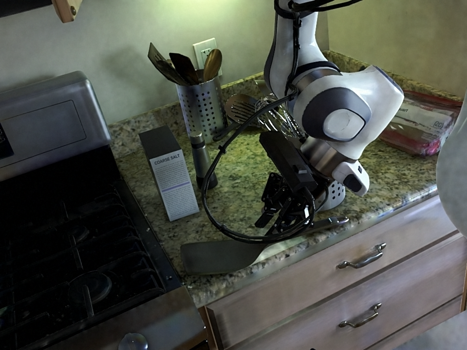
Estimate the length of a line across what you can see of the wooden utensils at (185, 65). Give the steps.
Actual span ≈ 8.5 cm
Edge pixels: (169, 53), (196, 73)
Span in pixels = sqrt((196 - 169)^2 + (73 - 53)^2) = 34 px
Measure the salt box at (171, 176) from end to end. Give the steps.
Actual span ≈ 21.0 cm
Edge pixels: (155, 128), (185, 216)
Span in pixels = sqrt((185 - 155)^2 + (216 - 128)^2) = 93 px
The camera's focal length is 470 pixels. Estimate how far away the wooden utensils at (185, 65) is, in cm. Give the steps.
Depth = focal length * actual span / span in pixels = 470 * 8.5 / 34 = 117.5 cm
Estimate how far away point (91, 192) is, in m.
1.171
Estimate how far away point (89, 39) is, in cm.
119.3
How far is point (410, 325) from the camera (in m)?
1.237
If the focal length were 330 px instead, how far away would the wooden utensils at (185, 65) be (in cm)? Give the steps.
Depth = focal length * actual span / span in pixels = 330 * 8.5 / 34 = 82.5 cm
